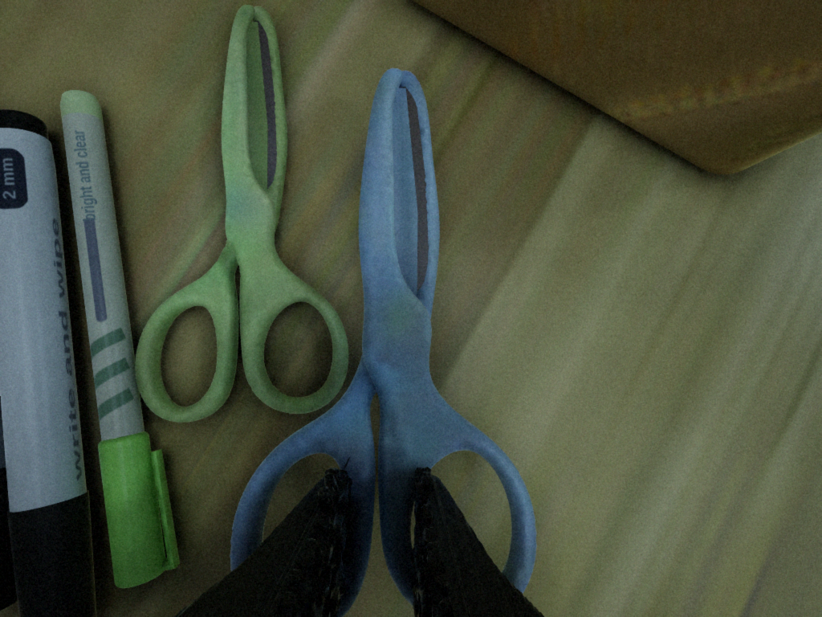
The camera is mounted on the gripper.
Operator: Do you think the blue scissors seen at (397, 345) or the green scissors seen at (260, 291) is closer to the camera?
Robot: the blue scissors
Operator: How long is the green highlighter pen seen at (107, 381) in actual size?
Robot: about 10 centimetres
